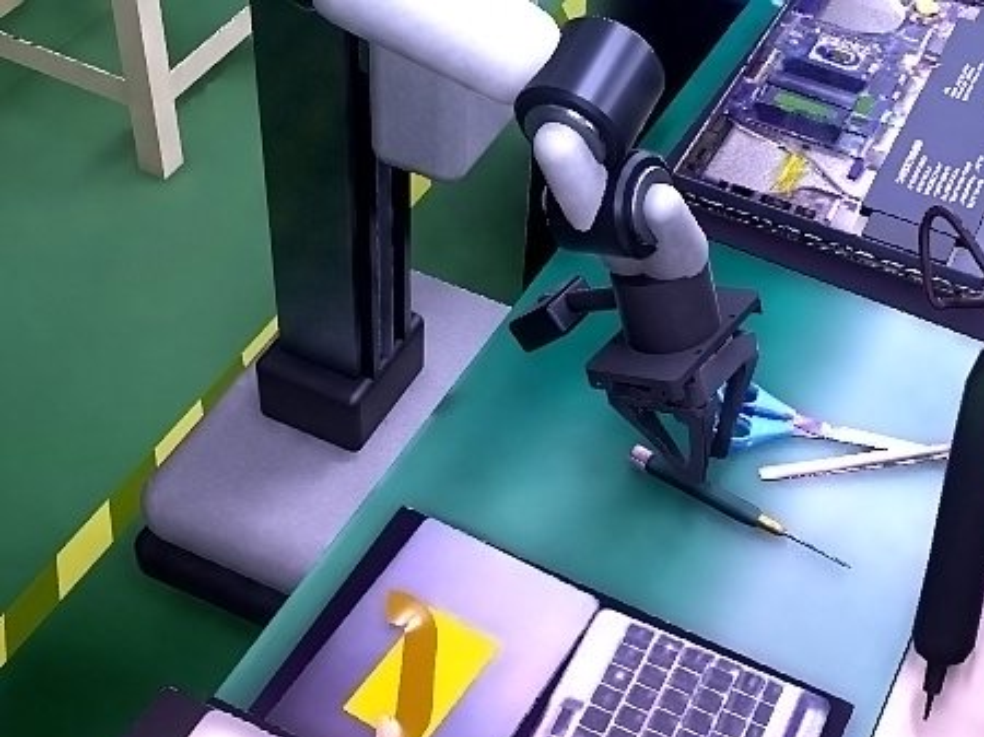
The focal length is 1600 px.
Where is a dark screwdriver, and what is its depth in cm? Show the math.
Location: (757, 517)
Endpoints: (629, 453), (848, 565)
Apparent size = √((848 − 629)² + (565 − 453)²) = 246 px
Real size ≈ 15.2 cm
Distance from the camera = focal length × real size ÷ apparent size = 1600 × 15.2 ÷ 246 = 98.9 cm
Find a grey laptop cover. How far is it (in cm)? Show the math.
Location: (510, 665)
Endpoints: (354, 607), (524, 722)
Apparent size = √((524 − 354)² + (722 − 607)²) = 205 px
Real size ≈ 12.1 cm
Distance from the camera = focal length × real size ÷ apparent size = 1600 × 12.1 ÷ 205 = 94.4 cm
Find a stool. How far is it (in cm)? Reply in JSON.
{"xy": [156, 95], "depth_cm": 227.5}
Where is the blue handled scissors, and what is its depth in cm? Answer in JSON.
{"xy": [788, 425], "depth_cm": 104.1}
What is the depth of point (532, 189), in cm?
193.9
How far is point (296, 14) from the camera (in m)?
1.401
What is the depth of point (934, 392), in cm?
108.2
